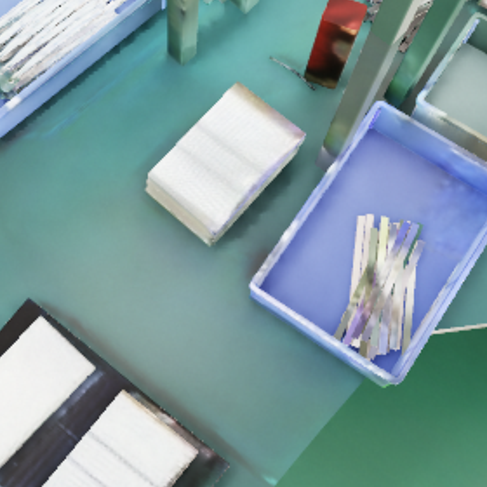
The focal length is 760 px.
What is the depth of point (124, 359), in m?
1.292
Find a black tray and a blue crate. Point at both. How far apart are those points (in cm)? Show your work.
Black tray: at (200, 473), depth ~ 120.0 cm
Blue crate: at (418, 186), depth ~ 137.9 cm
Gap across the image ~ 62.5 cm
Depth gap = 137.9 - 120.0 = 17.9 cm
Total distance = sqrt(gap across the image**2 + depth gap**2) = sqrt(62.5**2 + 17.9**2) = 65.0 cm
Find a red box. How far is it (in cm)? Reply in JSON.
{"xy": [345, 20], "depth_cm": 126.7}
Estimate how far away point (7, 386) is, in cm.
122.9
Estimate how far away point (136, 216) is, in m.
1.365
